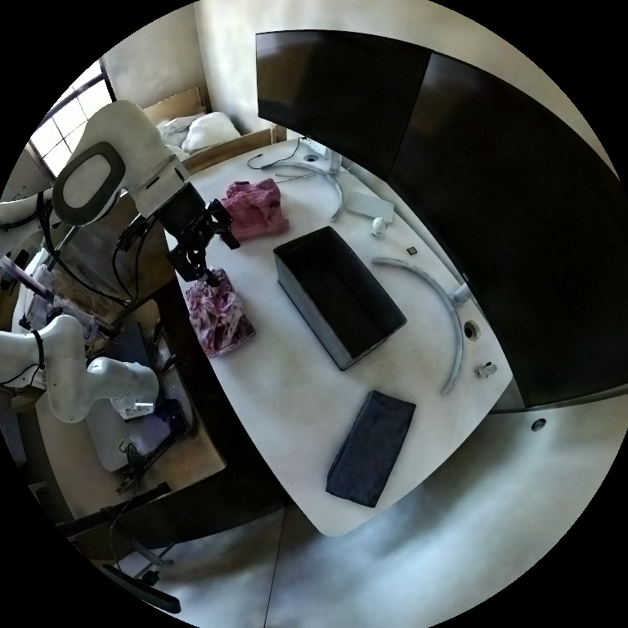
Question: Is the distance from the camera to the monitor near (571, 275) smaller than the distance from the camera to the dark folded cloth near (376, 437)?
Answer: Yes

Question: Quick one: how much further out is the flat white slab near (382, 210) than the open box near (339, 304)?
Answer: Around 13.0 centimeters

Question: between the spot at (338, 170) and the spot at (411, 390) which is further from camera
Answer: The spot at (338, 170)

Question: Depth of the spot at (446, 211) from the viewer?
Answer: Around 37.3 centimeters

